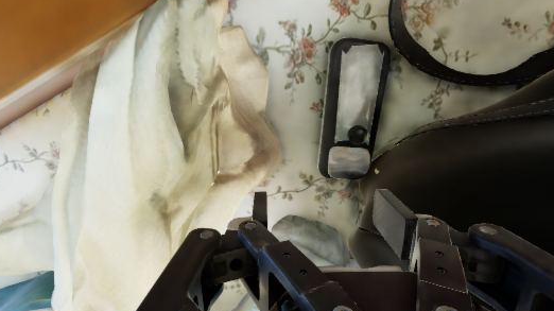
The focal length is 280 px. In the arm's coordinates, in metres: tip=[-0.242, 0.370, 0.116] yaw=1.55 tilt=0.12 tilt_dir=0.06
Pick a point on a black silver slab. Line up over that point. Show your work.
Black silver slab: at (360, 119)
Going straight down, the gripper lands at: (292, 128)
Gap right in the picture ~ 0.064 m
Gap up in the picture ~ 0.016 m
Picture right, in the arm's axes = (cos(yaw), sin(yaw)) = (cos(1.55), sin(1.55)) = (0.021, 1.000)
Picture up, in the arm's axes = (-sin(yaw), cos(yaw)) = (-1.000, 0.021)
Move = gap right * picture right + gap up * picture up = 0.064 * (0.021, 1.000) + 0.016 * (-1.000, 0.021) = (-0.015, 0.064) m
Target = tip + move = (-0.242, 0.370) + (-0.015, 0.064) = (-0.257, 0.434) m
Distance to move = sqrt((-0.015)**2 + 0.064**2) = 0.066 m
Lined up before the move (within 0.02 m)? 0.066 >= 0.02, so no
